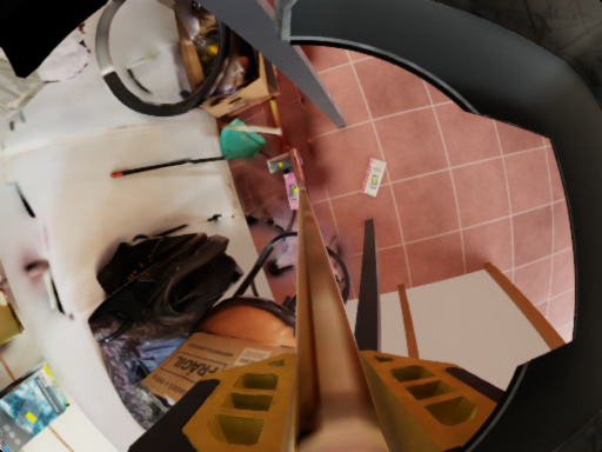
Quick one: the wooden stick at x=334, y=364 or the dustpan at x=247, y=144, which is farther out from the camera?
(a) the dustpan (b) the wooden stick

(a) the dustpan

What's the range from the camera to the stool at x=268, y=324?
(a) 974 mm (b) 606 mm (c) 234 mm (d) 377 mm

(b) 606 mm

Let me know the depth of the black ring at x=102, y=26.
(a) 906 mm (b) 498 mm

(b) 498 mm

The spot at x=494, y=224 is how far from the camera?
(a) 1066 mm (b) 575 mm

(a) 1066 mm

Which sits closer to the camera, the spot at x=114, y=272 or the spot at x=428, y=230, in this frame?
(a) the spot at x=428, y=230 (b) the spot at x=114, y=272

(b) the spot at x=114, y=272

How far is the wooden stick at x=334, y=364 away from the dustpan at x=247, y=144?
(a) 1293 mm (b) 842 mm

(a) 1293 mm

